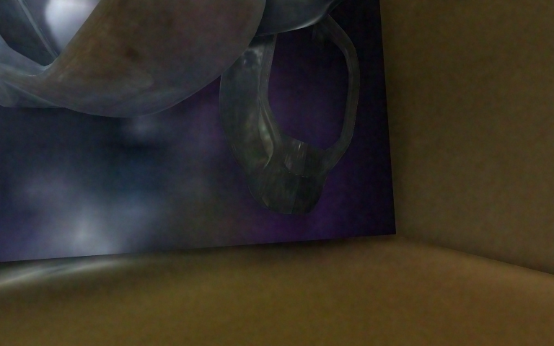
1. Estimate depth: the dark housing seen at column 283, row 177. Roughly is fine.
9 cm
2. From this vantage point, how far off is point column 464, row 161? Roughly is fine.
8 cm
3. Report the depth value at point column 504, row 157. Roughly is fine.
7 cm
4. Of point column 516, row 66 and point column 347, row 17, which lies nearer to the camera?
Point column 516, row 66
5. Looking at this photo, what's the depth of point column 37, row 176? Roughly is fine.
8 cm
6. What depth would a depth sensor at the camera report for point column 101, row 249? Roughly is fine.
8 cm
7. From this vantage point, how far off is point column 477, row 238? Roughly is fine.
8 cm
